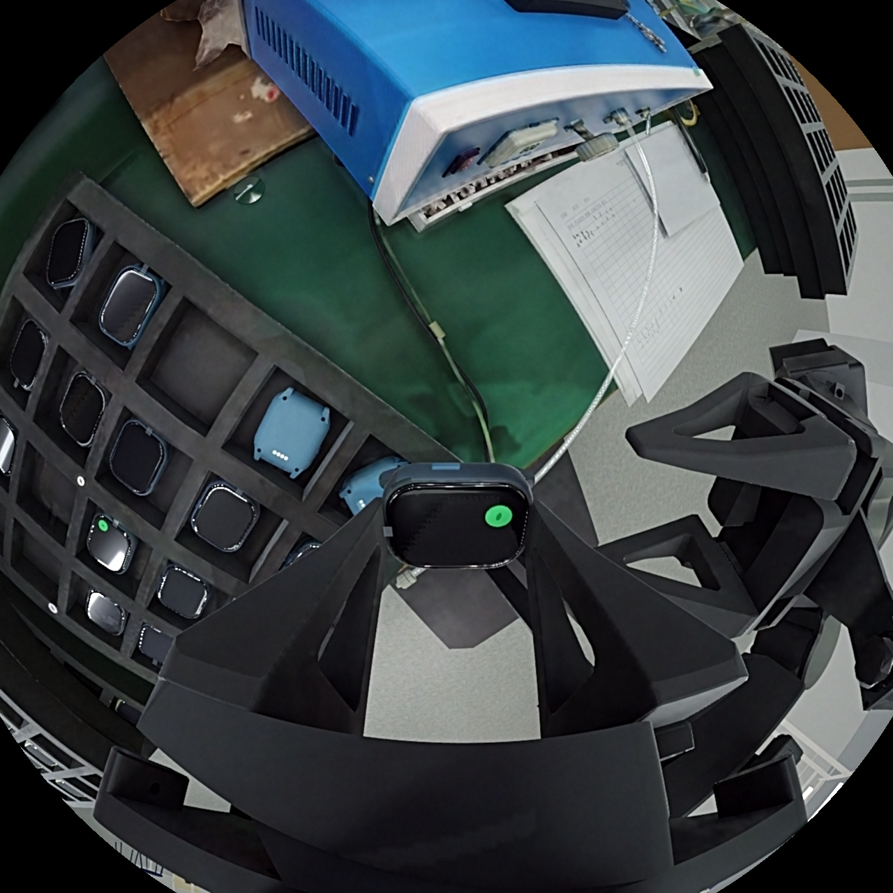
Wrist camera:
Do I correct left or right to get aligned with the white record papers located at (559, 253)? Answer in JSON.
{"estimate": "right"}
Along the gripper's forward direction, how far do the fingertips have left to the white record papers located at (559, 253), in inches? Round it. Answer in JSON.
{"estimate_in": 8}
